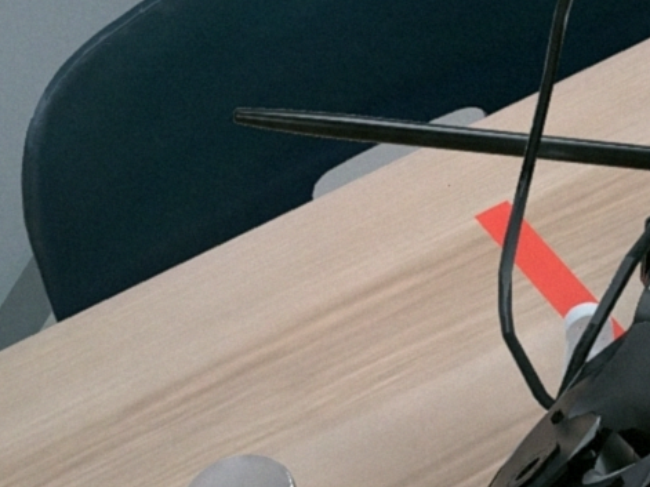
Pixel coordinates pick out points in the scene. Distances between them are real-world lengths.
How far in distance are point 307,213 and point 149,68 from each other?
11.7cm

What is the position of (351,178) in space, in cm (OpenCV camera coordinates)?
(2.4, -5.8, 262.4)

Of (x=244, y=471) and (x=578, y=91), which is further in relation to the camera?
(x=578, y=91)

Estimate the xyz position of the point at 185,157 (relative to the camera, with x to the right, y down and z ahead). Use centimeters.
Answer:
(-7.5, -4.6, 157.0)

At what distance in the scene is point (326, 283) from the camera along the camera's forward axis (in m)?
1.487

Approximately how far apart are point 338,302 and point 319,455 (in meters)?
0.104

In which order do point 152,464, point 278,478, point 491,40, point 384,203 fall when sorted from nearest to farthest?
point 278,478, point 152,464, point 384,203, point 491,40

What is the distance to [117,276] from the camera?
1555 mm

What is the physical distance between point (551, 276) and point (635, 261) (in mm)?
383

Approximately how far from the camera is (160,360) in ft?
4.815

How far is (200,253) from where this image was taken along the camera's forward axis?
5.216ft

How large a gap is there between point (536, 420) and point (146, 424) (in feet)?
0.636

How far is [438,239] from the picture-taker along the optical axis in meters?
1.497

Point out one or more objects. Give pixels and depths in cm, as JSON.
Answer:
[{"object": "black rod", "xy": [407, 135], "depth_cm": 132.1}]

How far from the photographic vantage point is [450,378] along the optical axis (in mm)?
1424

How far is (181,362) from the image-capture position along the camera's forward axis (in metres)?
1.464

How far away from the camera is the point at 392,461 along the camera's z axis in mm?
1391

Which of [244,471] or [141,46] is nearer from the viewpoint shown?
[244,471]
